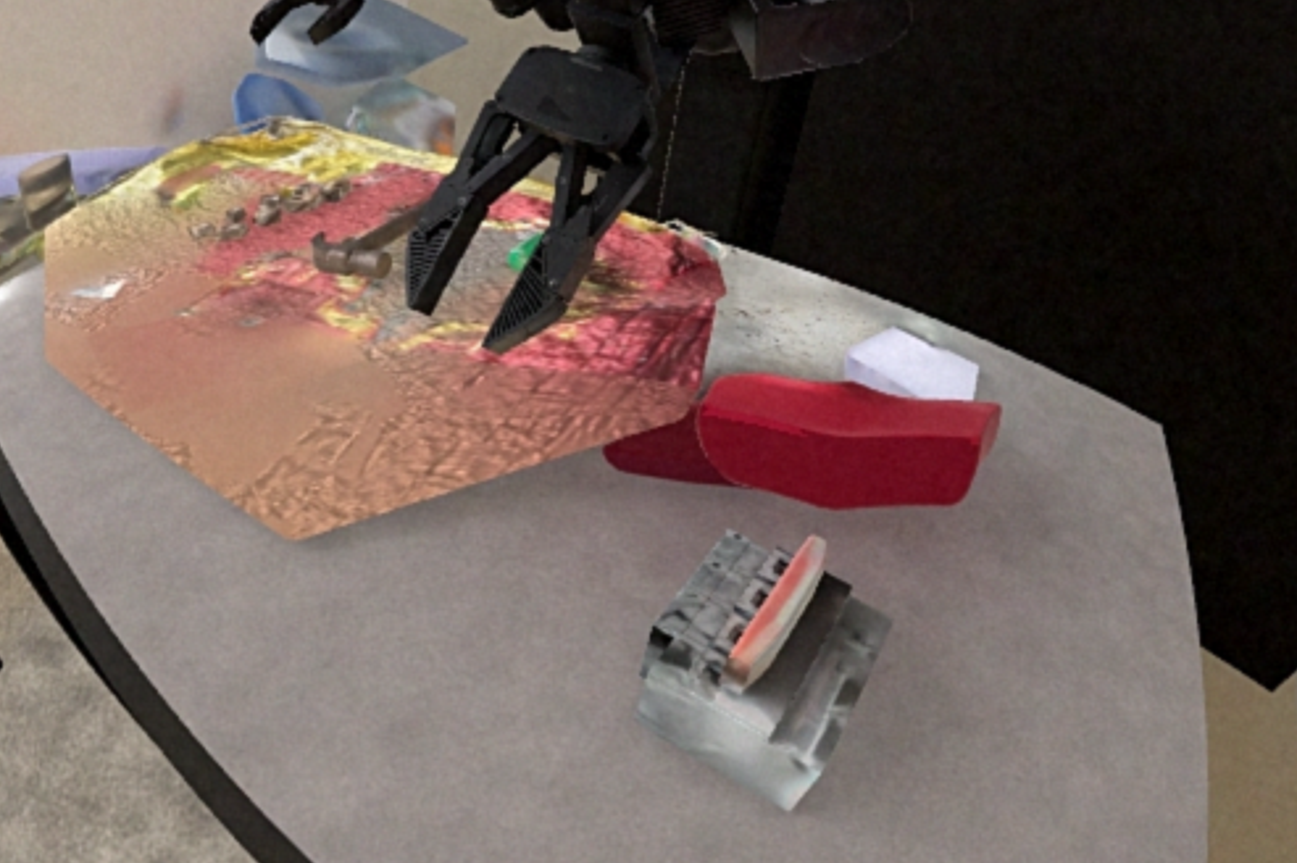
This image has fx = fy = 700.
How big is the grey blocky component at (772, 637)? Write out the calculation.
Physical size: about 11.9 cm
Endpoints: (701, 760), (828, 542)
Apparent size = sqrt((828 - 701)^2 + (760 - 542)^2) = 252 px
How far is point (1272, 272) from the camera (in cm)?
116.4
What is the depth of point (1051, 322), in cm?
159.1
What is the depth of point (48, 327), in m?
0.478
